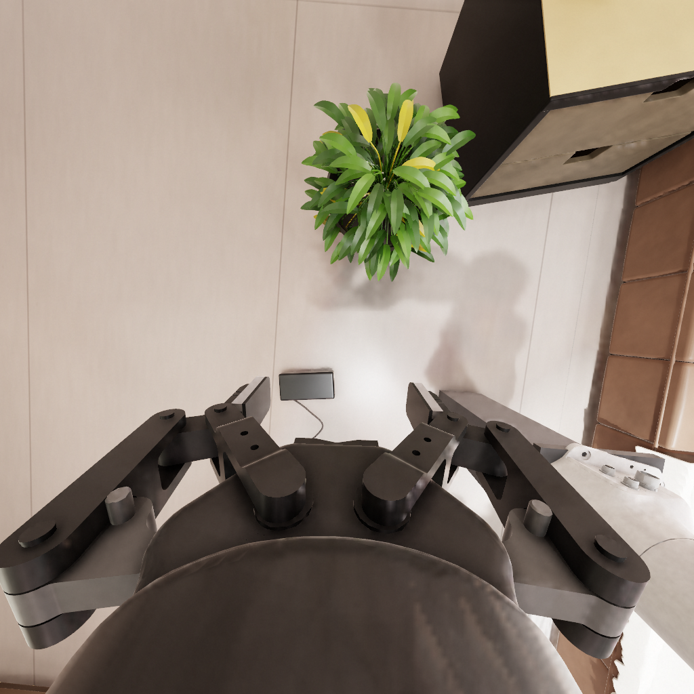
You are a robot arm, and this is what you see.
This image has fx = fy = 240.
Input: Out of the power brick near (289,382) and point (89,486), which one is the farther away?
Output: It would be the power brick near (289,382).
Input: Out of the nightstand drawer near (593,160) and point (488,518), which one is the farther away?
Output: It would be point (488,518).
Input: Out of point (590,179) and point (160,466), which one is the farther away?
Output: It would be point (590,179).
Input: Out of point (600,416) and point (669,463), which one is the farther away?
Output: It would be point (600,416).
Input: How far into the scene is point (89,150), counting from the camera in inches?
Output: Point (89,150) sits about 30.7 in away.
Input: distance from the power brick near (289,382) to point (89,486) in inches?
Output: 29.1 in
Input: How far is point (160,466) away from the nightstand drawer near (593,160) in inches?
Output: 40.4 in or so.
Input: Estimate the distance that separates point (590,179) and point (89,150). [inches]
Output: 61.3 in or so.
